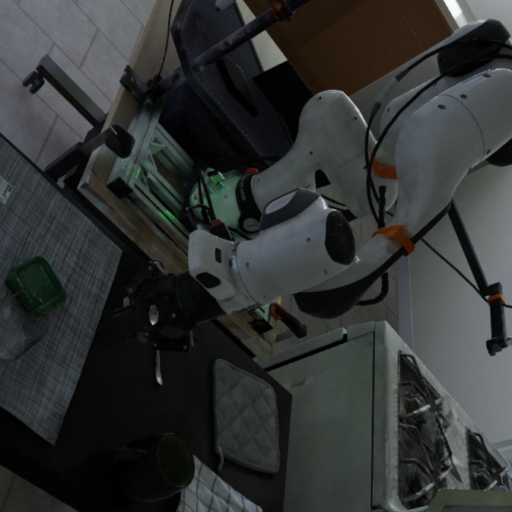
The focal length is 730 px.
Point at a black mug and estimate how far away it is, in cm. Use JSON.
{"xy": [166, 459], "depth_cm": 121.6}
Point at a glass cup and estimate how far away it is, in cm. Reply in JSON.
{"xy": [20, 315], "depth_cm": 107.7}
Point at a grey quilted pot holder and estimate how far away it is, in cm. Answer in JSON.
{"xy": [241, 434], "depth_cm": 147.2}
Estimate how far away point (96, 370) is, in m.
1.23
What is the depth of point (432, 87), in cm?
120.0
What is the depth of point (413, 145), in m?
0.98
